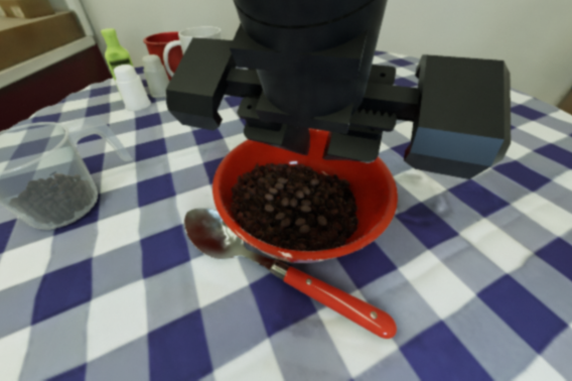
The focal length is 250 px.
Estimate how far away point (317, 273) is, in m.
0.218
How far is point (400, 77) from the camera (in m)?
0.530
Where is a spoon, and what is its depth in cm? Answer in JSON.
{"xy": [207, 234], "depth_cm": 24.2}
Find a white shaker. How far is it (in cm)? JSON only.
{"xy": [128, 85], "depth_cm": 42.5}
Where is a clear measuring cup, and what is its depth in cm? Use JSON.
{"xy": [49, 154], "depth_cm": 22.0}
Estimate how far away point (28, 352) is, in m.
0.181
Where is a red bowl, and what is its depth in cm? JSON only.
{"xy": [369, 194], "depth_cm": 24.6}
